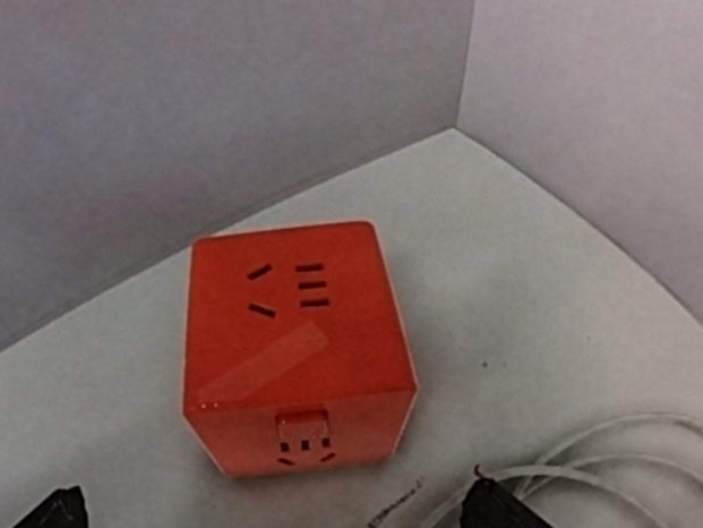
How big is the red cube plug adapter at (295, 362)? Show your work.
Physical size ≈ 7.9 cm
Edges: (280, 227), (307, 470)
Size in the image = √((307 - 280)² + (470 - 227)²) = 244 px
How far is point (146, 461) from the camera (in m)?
0.161
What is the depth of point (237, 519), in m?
0.147
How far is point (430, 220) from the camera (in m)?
0.223
